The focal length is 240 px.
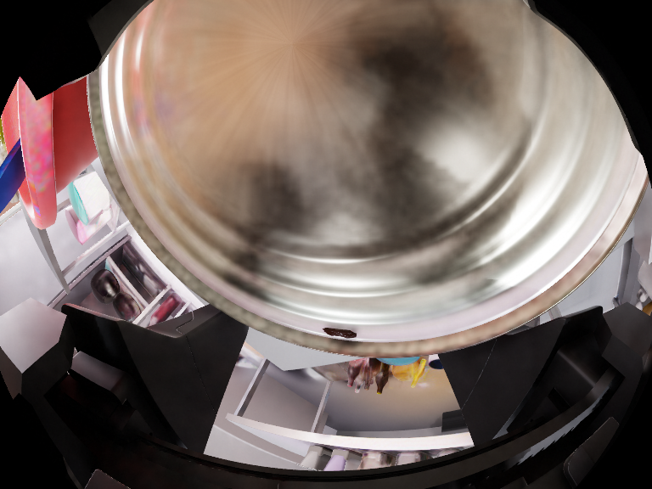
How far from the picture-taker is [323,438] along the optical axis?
0.648 m

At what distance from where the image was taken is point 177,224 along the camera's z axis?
2.50 inches

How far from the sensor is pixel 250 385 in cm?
121.9

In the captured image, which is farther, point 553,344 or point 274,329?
point 274,329

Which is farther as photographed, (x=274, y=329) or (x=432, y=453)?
(x=432, y=453)

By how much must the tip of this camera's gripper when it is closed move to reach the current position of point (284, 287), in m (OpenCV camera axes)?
(-0.017, -0.016, -0.045)

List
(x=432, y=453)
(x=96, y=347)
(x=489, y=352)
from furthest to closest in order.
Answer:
(x=432, y=453)
(x=489, y=352)
(x=96, y=347)

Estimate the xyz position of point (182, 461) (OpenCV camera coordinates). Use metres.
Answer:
(-0.028, 0.043, 0.028)

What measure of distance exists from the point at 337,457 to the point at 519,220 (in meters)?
0.871

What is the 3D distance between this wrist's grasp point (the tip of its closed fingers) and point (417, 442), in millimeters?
676

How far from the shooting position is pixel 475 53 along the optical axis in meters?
0.024

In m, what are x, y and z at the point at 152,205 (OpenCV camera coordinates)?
(-0.056, -0.012, 0.063)

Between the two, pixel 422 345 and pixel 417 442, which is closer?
pixel 422 345

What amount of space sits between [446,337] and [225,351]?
0.073m

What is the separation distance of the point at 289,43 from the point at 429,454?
2.797ft

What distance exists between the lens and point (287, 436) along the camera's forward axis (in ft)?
2.386

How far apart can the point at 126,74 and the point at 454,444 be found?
0.769 meters

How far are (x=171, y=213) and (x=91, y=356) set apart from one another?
0.158ft

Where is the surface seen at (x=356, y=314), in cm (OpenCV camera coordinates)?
(0.8, 1.9, 6.2)

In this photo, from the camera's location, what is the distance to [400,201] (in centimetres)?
4.2

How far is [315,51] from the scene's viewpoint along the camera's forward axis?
31mm

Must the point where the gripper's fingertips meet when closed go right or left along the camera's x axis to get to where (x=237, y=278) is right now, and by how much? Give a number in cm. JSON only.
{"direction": "left", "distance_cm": 3.3}

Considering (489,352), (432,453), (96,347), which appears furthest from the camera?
(432,453)

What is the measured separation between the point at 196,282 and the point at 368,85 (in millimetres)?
77

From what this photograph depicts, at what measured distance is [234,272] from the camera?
6.7 cm

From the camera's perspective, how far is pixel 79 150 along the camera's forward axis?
0.084m

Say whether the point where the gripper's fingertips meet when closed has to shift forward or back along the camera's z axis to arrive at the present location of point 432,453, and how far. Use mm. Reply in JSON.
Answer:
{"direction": "forward", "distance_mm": 354}
